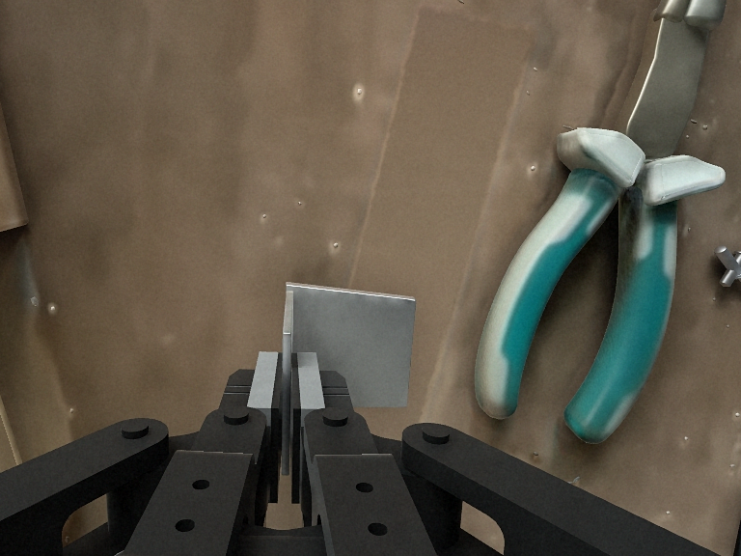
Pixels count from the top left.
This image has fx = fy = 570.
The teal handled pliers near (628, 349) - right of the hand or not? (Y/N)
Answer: Y.
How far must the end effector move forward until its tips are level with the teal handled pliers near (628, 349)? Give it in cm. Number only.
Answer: 5.7
